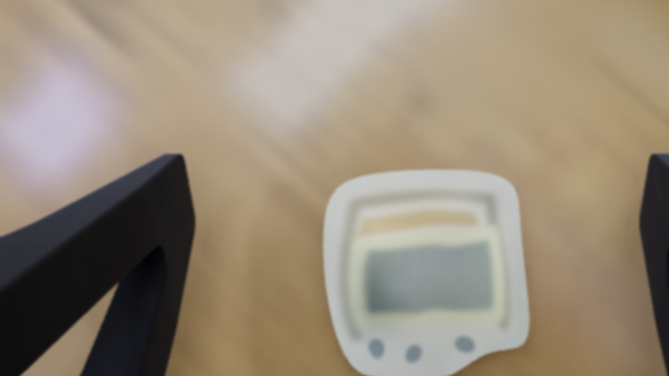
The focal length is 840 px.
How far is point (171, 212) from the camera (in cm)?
12.0
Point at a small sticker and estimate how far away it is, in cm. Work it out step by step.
Location: (462, 284)
Edges: (325, 284), (524, 264)
Apparent size = √((524 - 325)² + (284 - 264)²) = 200 px
Physical size ≈ 3.5 cm
Distance = focal length · physical size / apparent size = 840 · 3.5 / 200 = 14.7 cm
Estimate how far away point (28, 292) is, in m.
0.080
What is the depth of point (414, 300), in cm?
14.5
